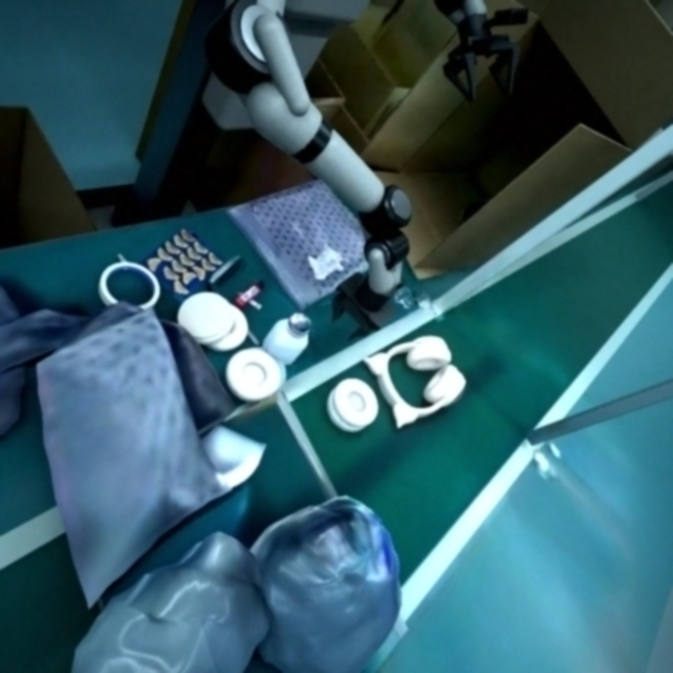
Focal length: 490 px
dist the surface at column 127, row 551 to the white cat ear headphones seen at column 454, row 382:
69.7 cm.
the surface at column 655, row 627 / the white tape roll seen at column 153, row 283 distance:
135.7 cm.
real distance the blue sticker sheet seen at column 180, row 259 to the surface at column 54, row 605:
56.4 cm.
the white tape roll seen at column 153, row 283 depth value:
83.7 cm.
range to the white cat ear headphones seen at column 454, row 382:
103.5 cm.
